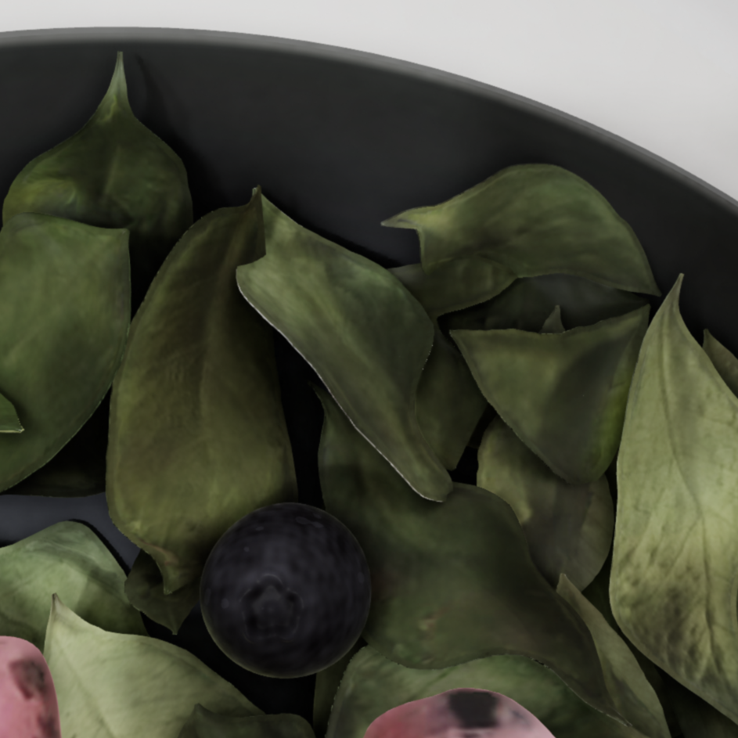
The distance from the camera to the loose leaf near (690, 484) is 0.101 meters.
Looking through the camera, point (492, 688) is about 0.089 meters away.
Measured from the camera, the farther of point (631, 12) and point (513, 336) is point (631, 12).
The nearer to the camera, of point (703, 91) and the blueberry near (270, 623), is the blueberry near (270, 623).
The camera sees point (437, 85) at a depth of 0.089 meters.
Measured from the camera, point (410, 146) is 0.097 meters away.
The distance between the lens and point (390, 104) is 0.092 meters.
